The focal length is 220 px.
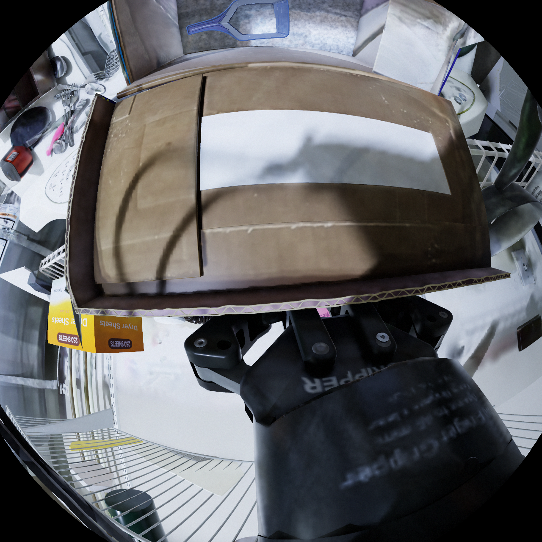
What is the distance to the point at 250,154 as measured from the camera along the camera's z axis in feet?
0.33

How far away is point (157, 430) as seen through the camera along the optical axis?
43.9 cm

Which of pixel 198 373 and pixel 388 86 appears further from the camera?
pixel 388 86

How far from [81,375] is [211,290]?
39.02 inches

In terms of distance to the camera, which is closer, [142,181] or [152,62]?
[142,181]

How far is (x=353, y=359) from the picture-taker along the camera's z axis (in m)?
0.07

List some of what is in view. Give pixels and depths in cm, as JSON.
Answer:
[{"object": "blue measuring cup", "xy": [280, 26], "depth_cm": 16.1}, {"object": "spoons", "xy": [61, 147], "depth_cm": 29.8}, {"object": "off-white flat panel", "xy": [221, 481], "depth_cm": 25.5}]

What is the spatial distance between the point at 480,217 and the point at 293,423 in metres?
0.18

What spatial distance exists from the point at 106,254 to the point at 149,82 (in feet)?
0.43

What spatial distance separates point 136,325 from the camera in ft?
0.97

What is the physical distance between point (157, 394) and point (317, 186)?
25.27 inches

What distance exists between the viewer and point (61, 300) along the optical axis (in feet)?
0.82

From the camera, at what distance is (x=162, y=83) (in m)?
0.10

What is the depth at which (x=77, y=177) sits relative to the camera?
88 mm

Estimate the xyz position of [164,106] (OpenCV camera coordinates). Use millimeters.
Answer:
(-68, -105, 99)

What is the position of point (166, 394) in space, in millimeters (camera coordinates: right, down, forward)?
(-283, 335, 477)

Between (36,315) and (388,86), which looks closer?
(388,86)

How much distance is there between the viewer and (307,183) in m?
0.10
